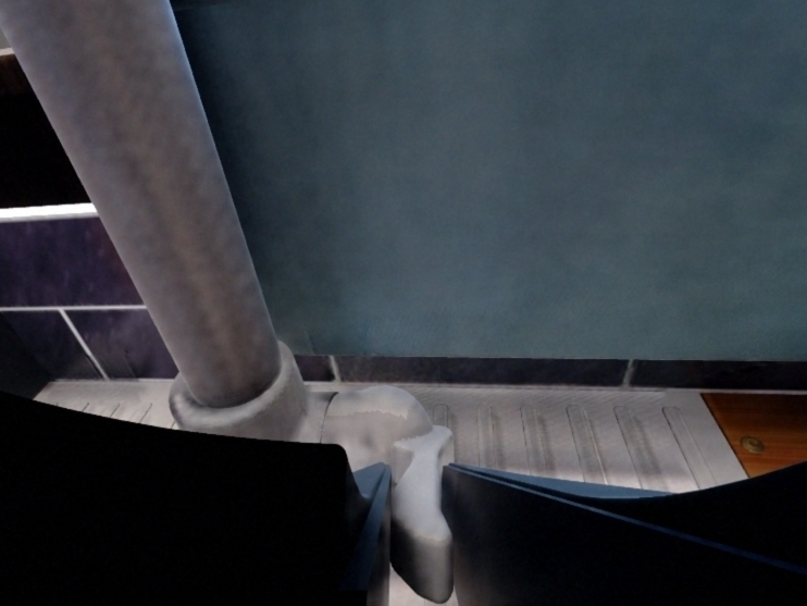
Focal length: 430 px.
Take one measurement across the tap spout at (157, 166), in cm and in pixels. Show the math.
Real span ≈ 2.5 cm
Endpoints: (91, 201), (213, 138)
Span in pixels = √((213 - 91)² + (201 - 138)²) = 137 px
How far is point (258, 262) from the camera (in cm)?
13.2
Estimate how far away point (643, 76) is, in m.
0.09
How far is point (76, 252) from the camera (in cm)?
18.4
